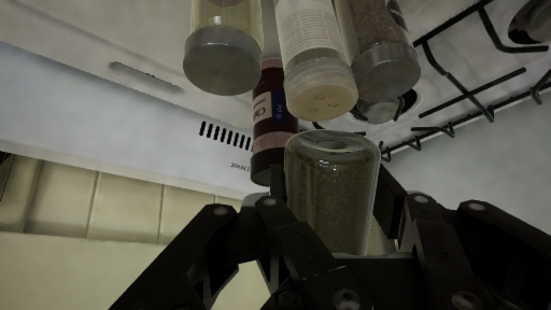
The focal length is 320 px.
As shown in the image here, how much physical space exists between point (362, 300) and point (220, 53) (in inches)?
5.49

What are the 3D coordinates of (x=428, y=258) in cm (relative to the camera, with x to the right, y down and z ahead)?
(4.1, 2.8, 8.6)

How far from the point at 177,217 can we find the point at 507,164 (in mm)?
526

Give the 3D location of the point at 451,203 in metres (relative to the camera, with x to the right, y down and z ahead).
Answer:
(0.315, 0.088, 0.572)

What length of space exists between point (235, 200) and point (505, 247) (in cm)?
43.4

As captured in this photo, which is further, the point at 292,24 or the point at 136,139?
the point at 136,139

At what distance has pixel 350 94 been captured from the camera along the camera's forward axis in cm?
19.6

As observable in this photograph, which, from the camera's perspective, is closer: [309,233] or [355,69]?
[309,233]

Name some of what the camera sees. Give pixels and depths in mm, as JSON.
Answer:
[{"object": "burner grate", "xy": [491, 117], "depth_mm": 465}]

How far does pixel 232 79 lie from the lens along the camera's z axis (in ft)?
0.618

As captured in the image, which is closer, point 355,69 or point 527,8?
point 355,69

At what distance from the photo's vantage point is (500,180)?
522 mm

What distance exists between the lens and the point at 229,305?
0.424 metres

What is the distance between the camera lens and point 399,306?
80 mm

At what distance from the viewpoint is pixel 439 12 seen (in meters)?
0.325

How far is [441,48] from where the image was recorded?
16.07 inches

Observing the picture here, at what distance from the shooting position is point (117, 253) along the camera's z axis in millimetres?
364

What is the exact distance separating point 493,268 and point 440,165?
0.537m
